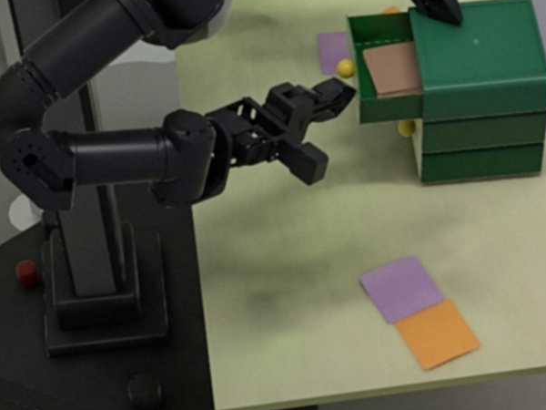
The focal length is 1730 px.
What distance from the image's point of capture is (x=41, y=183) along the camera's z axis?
89.53 inches

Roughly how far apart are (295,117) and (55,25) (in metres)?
0.423

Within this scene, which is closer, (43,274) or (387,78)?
(387,78)

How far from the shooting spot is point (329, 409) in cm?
338.9

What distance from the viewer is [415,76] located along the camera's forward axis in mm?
2708

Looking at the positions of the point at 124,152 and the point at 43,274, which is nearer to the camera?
the point at 124,152

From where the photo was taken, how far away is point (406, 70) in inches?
106.92

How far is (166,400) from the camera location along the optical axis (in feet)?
10.057

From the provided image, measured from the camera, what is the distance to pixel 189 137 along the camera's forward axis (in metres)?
2.380

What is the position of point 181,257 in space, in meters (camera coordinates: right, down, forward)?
(-0.172, 0.099, 3.266)

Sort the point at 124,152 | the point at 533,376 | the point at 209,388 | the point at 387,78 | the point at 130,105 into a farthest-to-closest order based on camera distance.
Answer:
the point at 130,105 → the point at 533,376 → the point at 209,388 → the point at 387,78 → the point at 124,152

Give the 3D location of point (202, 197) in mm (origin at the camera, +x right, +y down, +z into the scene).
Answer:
(-100, -11, 2468)

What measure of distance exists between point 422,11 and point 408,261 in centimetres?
39.1

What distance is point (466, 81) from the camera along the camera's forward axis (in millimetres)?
2610

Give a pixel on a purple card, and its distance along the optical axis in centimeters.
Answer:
(396, 286), 264.6 centimeters

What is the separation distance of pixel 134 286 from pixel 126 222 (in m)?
0.146

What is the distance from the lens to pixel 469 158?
107.46 inches

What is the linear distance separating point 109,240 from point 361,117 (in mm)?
564
